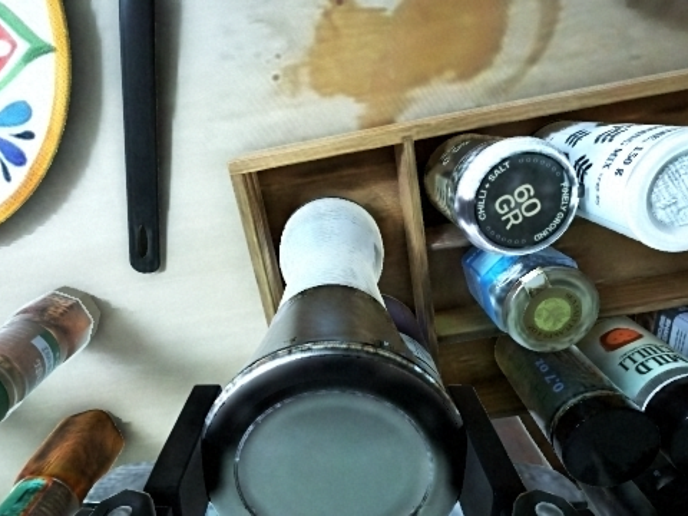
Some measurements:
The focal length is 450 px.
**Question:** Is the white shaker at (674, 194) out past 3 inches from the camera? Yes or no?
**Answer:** Yes

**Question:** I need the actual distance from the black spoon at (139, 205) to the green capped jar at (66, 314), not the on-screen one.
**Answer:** 3.3 inches

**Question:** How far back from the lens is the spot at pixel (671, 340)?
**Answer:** 11.4 inches

